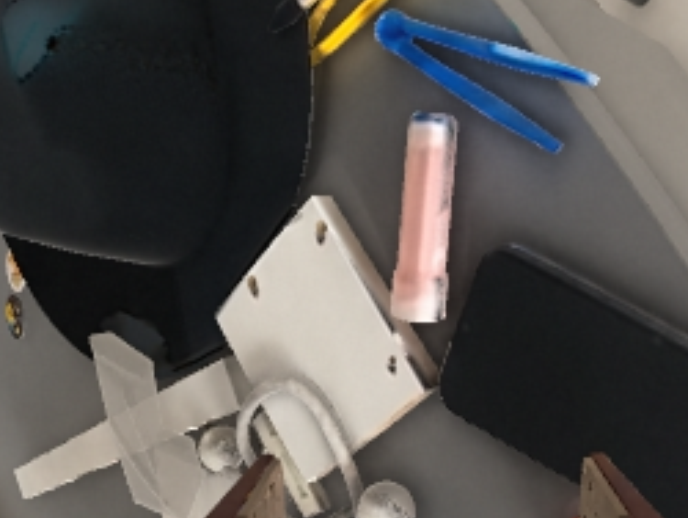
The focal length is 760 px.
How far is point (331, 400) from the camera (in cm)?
37.2
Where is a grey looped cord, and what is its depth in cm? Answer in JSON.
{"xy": [383, 505], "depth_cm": 34.8}
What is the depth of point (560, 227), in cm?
30.4
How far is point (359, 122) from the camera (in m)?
0.357
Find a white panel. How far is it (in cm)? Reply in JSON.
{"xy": [276, 318], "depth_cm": 38.8}
